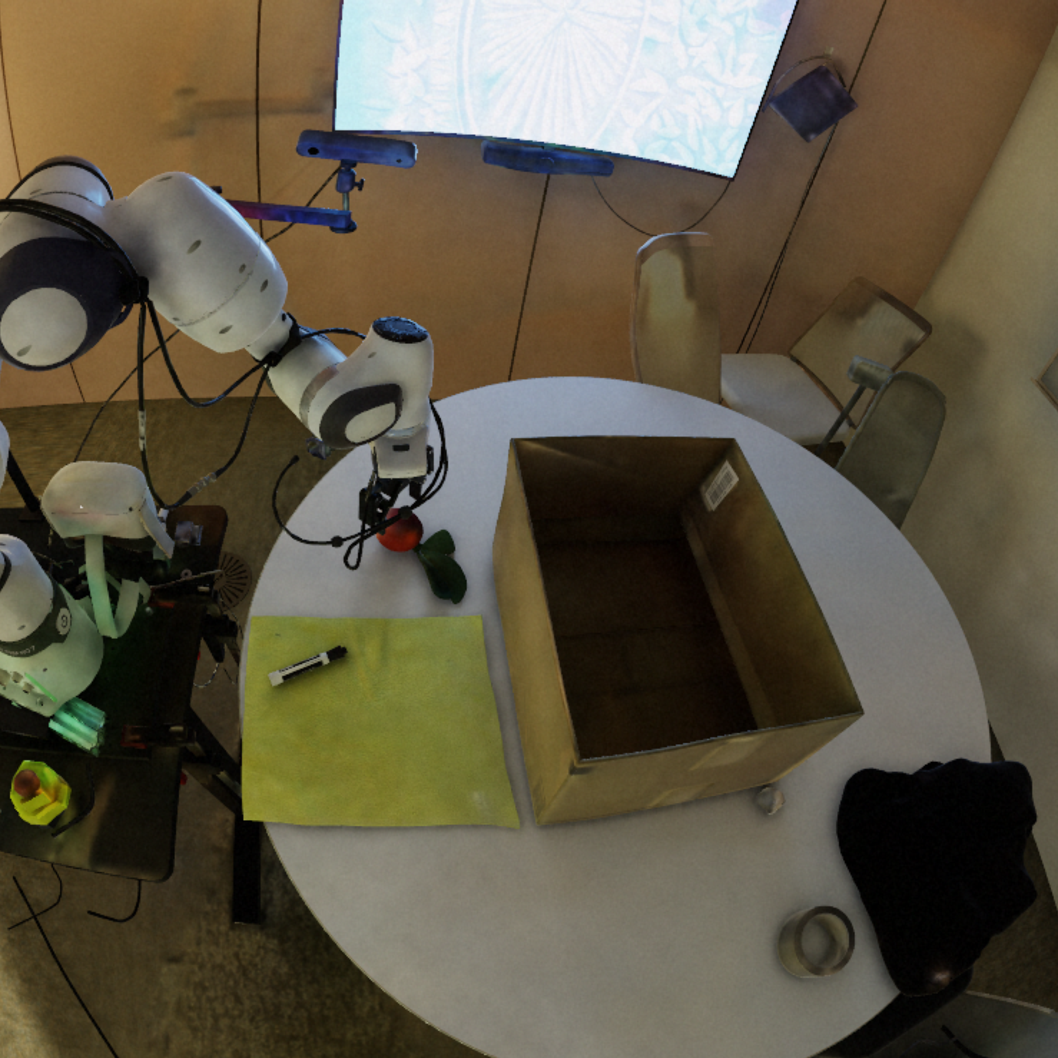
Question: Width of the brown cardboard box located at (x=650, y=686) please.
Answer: 0.427 m.

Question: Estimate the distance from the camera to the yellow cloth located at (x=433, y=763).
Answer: 0.790 m.

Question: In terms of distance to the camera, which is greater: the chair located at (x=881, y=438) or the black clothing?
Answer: The chair.

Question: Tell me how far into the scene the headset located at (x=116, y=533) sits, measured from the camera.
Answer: 0.695 m.

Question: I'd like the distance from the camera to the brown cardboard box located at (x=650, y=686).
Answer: 0.932 m.

